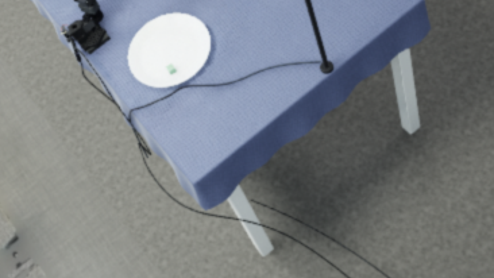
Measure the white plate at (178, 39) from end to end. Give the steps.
Physical size ≈ 24.3 cm
Endpoints: (131, 69), (207, 30)
Apparent size = √((207 - 131)² + (69 - 30)²) = 85 px
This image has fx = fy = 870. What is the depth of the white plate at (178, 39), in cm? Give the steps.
Distance from the camera = focal length × physical size / apparent size = 870 × 24.3 / 85 = 248.7 cm
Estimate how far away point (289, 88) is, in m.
2.308
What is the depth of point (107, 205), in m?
3.112
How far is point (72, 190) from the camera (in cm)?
318.9
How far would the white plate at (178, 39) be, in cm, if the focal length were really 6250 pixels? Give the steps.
Distance from the camera = focal length × physical size / apparent size = 6250 × 24.3 / 85 = 1786.8 cm
